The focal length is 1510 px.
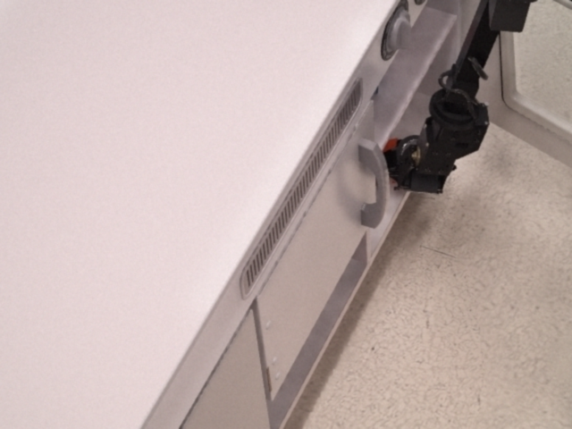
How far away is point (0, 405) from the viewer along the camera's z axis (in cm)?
111.1

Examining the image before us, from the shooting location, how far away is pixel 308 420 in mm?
1643

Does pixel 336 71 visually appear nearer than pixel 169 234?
No

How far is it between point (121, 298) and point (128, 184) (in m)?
0.110

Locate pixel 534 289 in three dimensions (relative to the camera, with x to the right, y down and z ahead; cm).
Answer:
(28.3, 8.5, 172.5)

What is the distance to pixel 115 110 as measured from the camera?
1273mm

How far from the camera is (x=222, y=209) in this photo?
120.5 centimetres

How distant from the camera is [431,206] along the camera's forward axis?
1802mm

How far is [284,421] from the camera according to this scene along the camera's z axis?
1520 mm

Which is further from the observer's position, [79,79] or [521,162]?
[521,162]

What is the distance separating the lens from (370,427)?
163.3cm

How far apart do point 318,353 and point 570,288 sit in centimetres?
33.9

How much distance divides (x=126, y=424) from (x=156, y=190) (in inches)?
8.33

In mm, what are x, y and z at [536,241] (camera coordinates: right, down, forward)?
(292, 32, 1763)

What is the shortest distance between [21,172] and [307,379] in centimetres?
44.0

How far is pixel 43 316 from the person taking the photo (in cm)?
115.5

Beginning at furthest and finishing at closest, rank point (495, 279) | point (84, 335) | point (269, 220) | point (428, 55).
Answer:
point (495, 279) > point (428, 55) > point (269, 220) > point (84, 335)

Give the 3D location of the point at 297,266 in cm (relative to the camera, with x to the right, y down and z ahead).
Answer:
(1.0, 4.6, 134.4)

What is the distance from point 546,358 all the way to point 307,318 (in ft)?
1.200

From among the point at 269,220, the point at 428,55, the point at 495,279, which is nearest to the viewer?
the point at 269,220

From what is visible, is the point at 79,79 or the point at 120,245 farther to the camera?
the point at 79,79

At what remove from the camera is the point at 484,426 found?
5.333 feet

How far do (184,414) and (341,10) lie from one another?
383 mm
